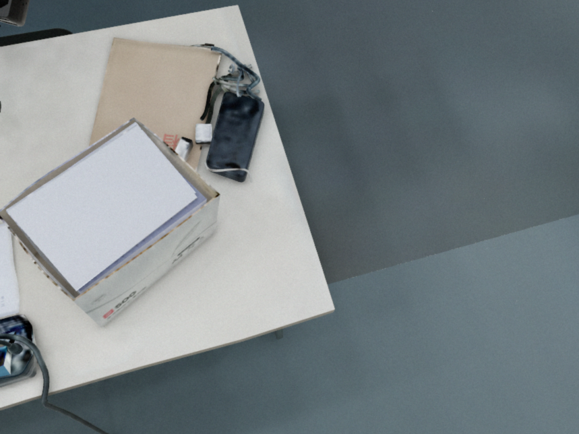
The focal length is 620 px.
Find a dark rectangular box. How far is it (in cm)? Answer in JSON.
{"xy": [244, 131], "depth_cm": 149.5}
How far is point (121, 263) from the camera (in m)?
1.178
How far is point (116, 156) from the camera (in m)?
1.218
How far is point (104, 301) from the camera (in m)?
1.208
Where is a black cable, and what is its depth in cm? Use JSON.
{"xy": [45, 393], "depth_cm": 122.1}
